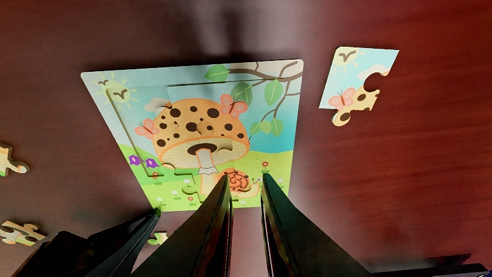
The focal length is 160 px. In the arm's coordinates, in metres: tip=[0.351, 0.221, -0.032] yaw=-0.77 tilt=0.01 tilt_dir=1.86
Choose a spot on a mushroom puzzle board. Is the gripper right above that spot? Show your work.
Mushroom puzzle board: at (131, 90)
Spot straight below the gripper: (244, 143)
Error right in the image: about -0.076 m
Error up in the image: about 0.046 m
Image right, in the arm's axes = (cos(yaw), sin(yaw)) = (cos(-0.77), sin(-0.77)) = (0.718, -0.696)
Image up, in the arm's axes = (-sin(yaw), cos(yaw)) = (0.696, 0.718)
Move = error right * image right + error up * image up = -0.076 * (0.718, -0.696) + 0.046 * (0.696, 0.718) = (-0.023, 0.086) m
Target = tip + move = (0.351, 0.221) + (-0.023, 0.086) = (0.328, 0.307) m
Length of the move = sqrt((-0.023)^2 + 0.086^2) = 0.089 m
Lined up (within 0.02 m)? 0.089 >= 0.02, so no
